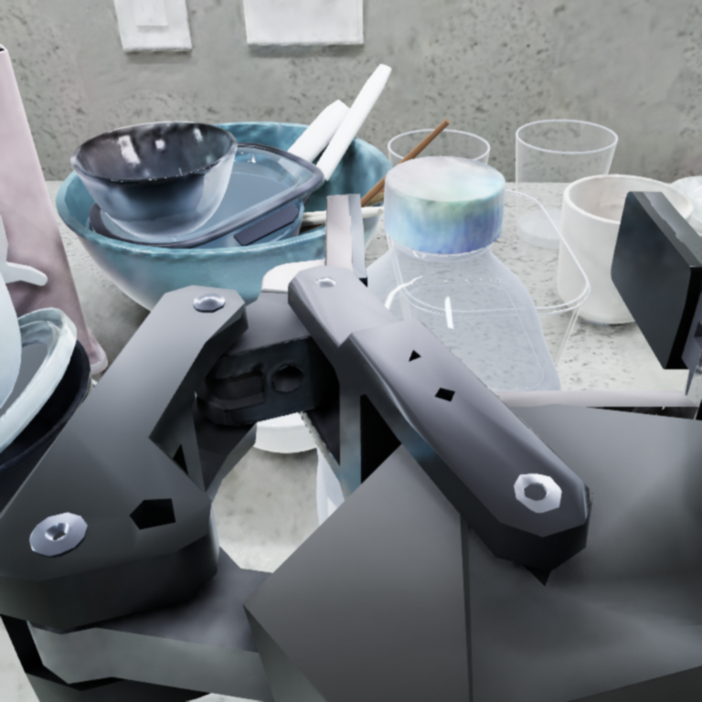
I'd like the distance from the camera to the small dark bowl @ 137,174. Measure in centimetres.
roughly 58 centimeters

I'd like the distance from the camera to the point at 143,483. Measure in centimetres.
roughly 8 centimeters

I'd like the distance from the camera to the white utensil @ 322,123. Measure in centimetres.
roughly 66 centimeters

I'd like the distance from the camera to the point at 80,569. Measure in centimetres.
roughly 7 centimeters

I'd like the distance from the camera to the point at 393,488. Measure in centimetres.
roughly 9 centimeters

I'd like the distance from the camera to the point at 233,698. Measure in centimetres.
roughly 35 centimeters

